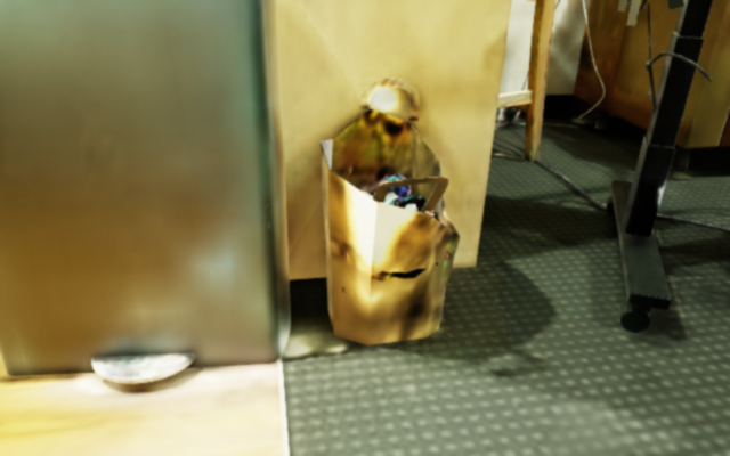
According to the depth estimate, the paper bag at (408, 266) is 94.0 cm from the camera.
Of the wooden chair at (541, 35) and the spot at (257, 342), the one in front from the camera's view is the spot at (257, 342).
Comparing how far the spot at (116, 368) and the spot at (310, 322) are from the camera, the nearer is the spot at (116, 368).
